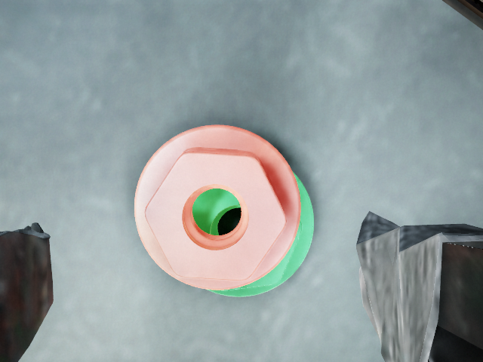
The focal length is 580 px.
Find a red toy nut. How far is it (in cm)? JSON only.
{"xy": [158, 214], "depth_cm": 10.8}
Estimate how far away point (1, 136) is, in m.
0.13
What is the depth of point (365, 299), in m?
0.09
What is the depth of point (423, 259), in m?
0.07
